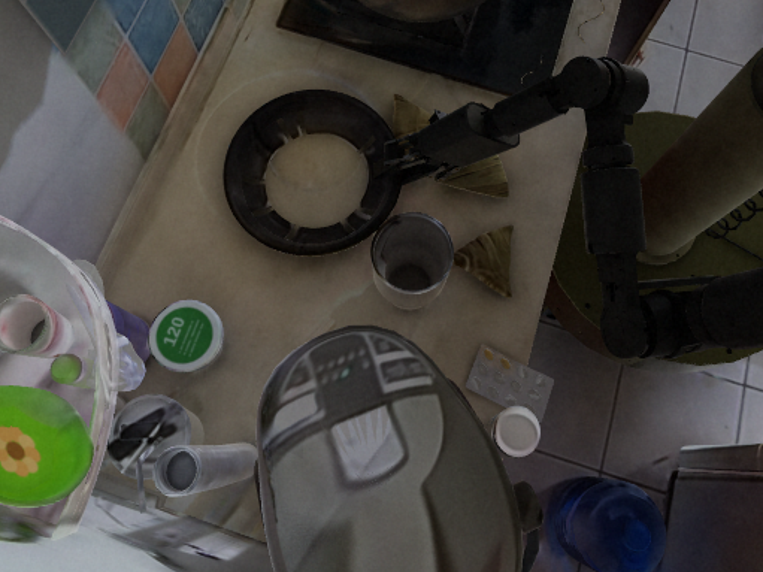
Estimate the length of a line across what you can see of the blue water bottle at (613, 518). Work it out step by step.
True size ≈ 18.4 cm
Edge pixels: (586, 565), (634, 484)
Size in the image = √((634 - 586)² + (565 - 484)²) = 94 px
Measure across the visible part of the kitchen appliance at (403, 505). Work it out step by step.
True size ≈ 23.3 cm
Edge pixels: (261, 516), (535, 495)
Size in the image = √((535 - 261)² + (516 - 495)²) = 275 px
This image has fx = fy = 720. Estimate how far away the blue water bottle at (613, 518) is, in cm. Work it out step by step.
Distance from the camera = focal length · true size / size in the image = 720 · 18.4 / 94 = 140.9 cm
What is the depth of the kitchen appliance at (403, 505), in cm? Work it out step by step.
Distance from the camera = focal length · true size / size in the image = 720 · 23.3 / 275 = 61.0 cm
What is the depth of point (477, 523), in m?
0.588
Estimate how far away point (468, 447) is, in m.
0.612
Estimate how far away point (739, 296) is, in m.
0.664
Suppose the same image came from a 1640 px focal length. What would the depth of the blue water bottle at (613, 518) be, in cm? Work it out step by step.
Distance from the camera = focal length · true size / size in the image = 1640 · 18.4 / 94 = 321.0 cm
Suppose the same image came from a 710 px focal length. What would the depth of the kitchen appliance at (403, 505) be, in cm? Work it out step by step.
Distance from the camera = focal length · true size / size in the image = 710 · 23.3 / 275 = 60.2 cm
